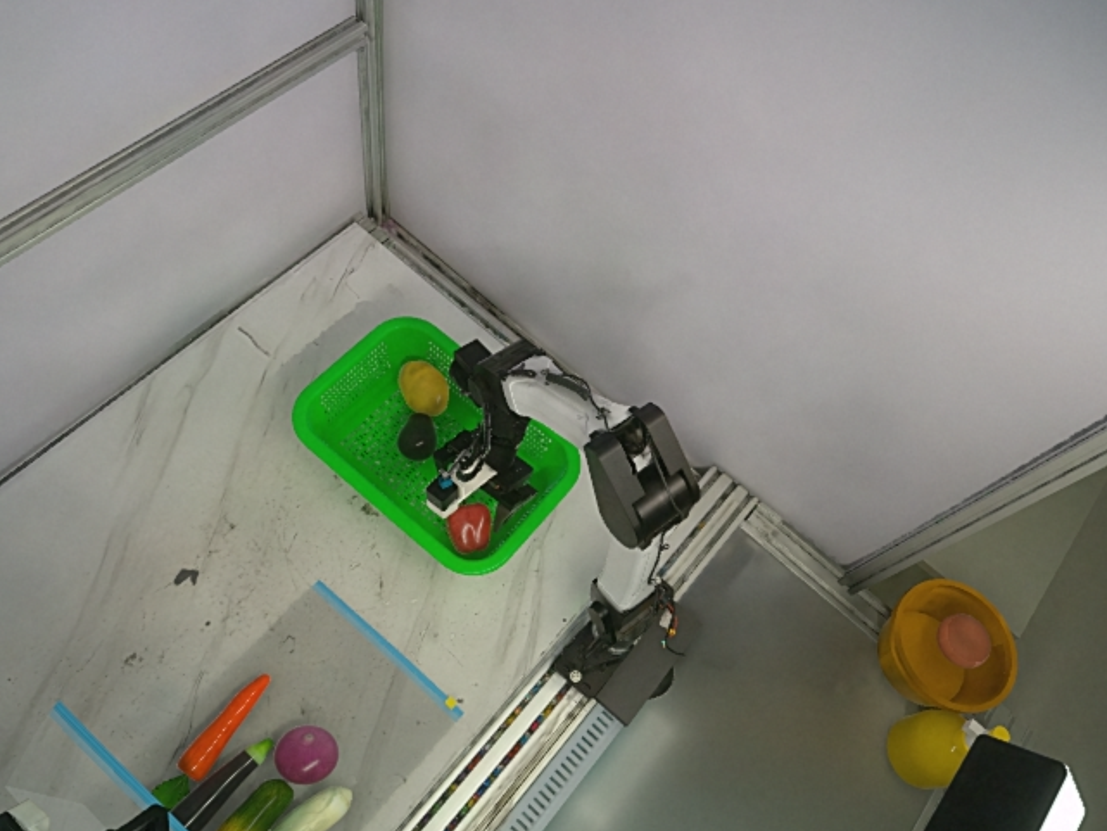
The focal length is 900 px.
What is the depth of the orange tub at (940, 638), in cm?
121.3
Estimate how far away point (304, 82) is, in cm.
120.8
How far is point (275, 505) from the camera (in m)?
1.275
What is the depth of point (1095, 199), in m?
0.750
